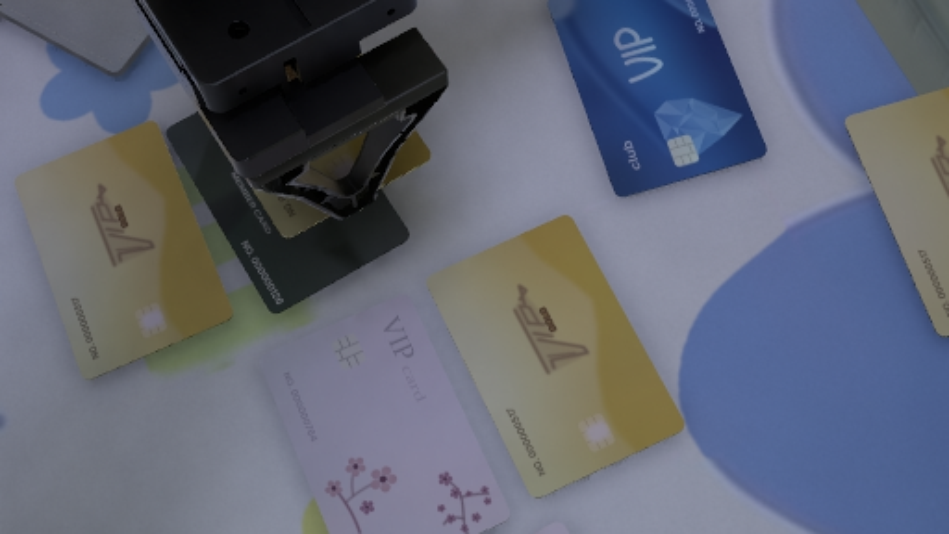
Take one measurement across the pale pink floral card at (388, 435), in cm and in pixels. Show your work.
True span: about 5.5 cm
Edge pixels: (304, 473), (461, 404)
Span in pixels = sqrt((461 - 304)^2 + (473 - 404)^2) = 171 px
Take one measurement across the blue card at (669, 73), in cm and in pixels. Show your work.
True span: about 5.5 cm
Edge pixels: (582, 105), (728, 53)
Span in pixels = sqrt((728 - 582)^2 + (105 - 53)^2) = 155 px
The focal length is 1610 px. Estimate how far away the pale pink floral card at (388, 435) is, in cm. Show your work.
Distance = focal length * true span / span in pixels = 1610 * 5.5 / 171 = 51.8 cm
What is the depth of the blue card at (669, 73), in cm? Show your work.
Distance = focal length * true span / span in pixels = 1610 * 5.5 / 155 = 57.1 cm
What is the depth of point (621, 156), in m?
0.552
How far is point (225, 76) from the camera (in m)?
0.411
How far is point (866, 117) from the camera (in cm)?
54.9
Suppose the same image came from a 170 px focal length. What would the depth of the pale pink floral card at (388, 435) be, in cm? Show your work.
Distance = focal length * true span / span in pixels = 170 * 5.5 / 171 = 5.5 cm
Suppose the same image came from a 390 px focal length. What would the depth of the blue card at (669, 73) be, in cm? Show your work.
Distance = focal length * true span / span in pixels = 390 * 5.5 / 155 = 13.8 cm
